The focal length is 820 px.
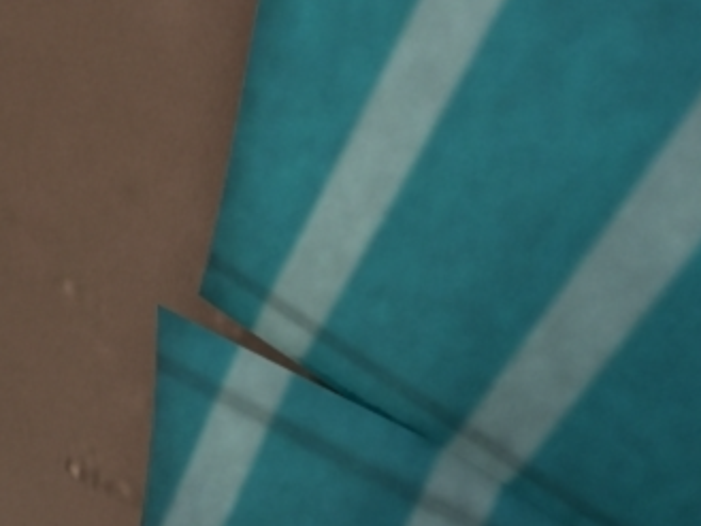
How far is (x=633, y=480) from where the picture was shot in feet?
0.29

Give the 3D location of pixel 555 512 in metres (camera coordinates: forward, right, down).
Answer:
(0.093, 0.021, 0.026)

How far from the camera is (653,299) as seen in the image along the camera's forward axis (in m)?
0.08

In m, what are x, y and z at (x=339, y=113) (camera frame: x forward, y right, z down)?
(0.084, -0.001, -0.015)

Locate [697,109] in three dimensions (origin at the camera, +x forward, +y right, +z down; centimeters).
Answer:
(7.3, 2.8, -1.3)

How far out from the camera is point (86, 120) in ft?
0.38

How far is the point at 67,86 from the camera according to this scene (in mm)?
114

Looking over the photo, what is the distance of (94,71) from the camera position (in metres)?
0.11

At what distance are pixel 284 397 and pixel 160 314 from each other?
1.8 cm

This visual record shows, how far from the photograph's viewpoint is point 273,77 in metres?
0.09

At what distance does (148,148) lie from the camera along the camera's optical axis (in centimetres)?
11.3

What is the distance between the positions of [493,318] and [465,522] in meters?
0.02

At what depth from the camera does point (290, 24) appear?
0.271 ft

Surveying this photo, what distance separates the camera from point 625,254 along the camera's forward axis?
8.0 centimetres
